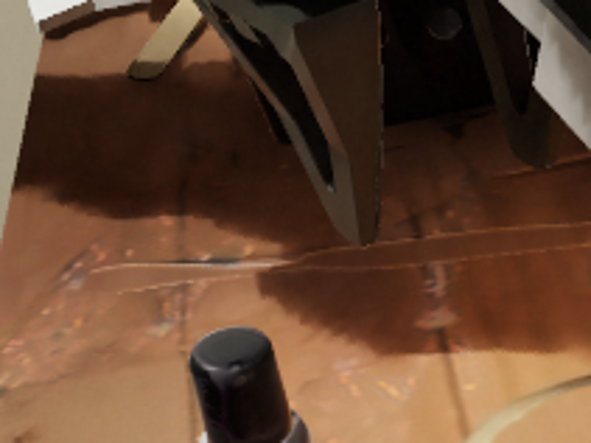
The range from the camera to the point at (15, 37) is 85.5 inches.
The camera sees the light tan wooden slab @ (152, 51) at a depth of 32.2 inches.
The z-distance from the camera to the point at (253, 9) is 14.7 inches.
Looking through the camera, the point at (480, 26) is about 17.3 inches away.
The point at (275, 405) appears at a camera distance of 16.5 inches.
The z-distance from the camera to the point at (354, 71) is 14.7 inches.
